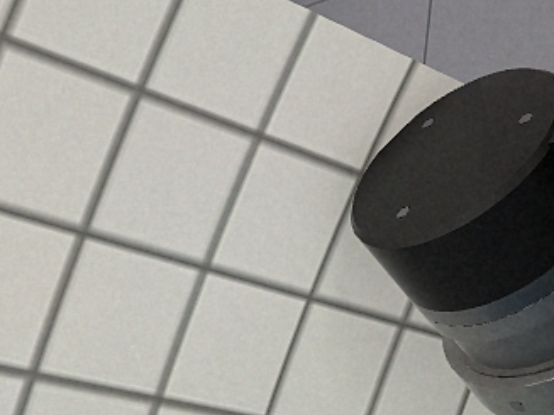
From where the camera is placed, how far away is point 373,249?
0.35 metres

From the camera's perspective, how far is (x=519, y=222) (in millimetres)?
324

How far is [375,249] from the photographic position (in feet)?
1.14

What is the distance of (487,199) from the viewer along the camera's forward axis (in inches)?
12.66

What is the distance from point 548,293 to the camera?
33.4 cm

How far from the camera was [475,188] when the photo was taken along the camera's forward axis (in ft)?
1.08

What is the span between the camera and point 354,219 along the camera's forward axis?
14.18 inches

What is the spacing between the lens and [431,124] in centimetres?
38.7

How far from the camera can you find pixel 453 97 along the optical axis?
37.8 cm
